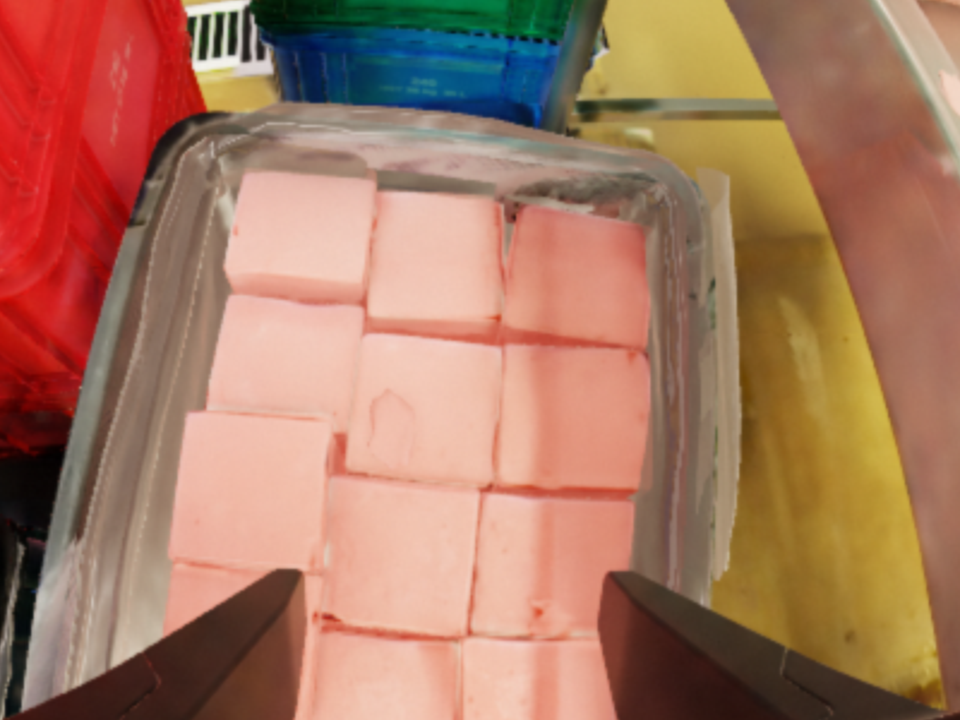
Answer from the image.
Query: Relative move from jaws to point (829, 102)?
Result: 0.190 metres right; 0.116 metres up; 0.220 metres forward.
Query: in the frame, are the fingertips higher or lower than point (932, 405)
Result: Lower.
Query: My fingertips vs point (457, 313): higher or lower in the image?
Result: Lower.
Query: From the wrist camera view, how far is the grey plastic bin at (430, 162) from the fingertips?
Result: ~0.386 metres.
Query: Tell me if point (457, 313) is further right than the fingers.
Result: Yes.
